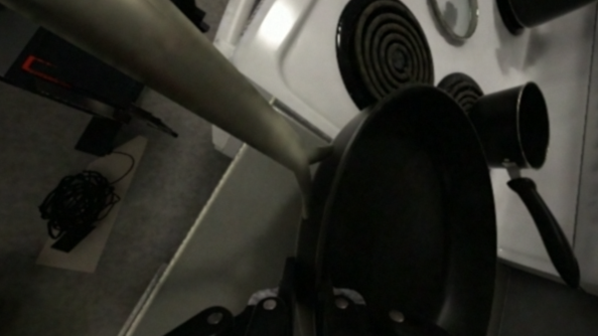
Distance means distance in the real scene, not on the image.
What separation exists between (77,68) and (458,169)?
0.524 meters

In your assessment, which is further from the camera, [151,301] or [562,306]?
[562,306]

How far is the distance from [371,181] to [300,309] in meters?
0.109

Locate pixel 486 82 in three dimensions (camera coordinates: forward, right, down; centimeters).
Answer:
(37.1, 39.4, -17.9)

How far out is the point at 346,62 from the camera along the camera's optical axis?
219 millimetres

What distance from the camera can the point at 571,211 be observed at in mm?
310

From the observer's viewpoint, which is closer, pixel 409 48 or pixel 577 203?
pixel 409 48

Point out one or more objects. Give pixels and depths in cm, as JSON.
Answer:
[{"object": "small black pot", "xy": [501, 118], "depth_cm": 26.7}]

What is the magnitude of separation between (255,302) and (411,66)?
1.041 ft

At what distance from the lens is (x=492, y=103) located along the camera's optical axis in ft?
0.930

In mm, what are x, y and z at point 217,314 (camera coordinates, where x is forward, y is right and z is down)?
(69, -28, 51)

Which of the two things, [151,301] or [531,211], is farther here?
[531,211]

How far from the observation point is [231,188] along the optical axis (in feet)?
0.549

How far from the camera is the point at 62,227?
0.756 metres

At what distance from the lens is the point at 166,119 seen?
90.8 centimetres

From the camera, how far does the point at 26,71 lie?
25.1 centimetres

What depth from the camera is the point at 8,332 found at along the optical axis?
0.733 m

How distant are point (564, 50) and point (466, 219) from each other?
57.6cm
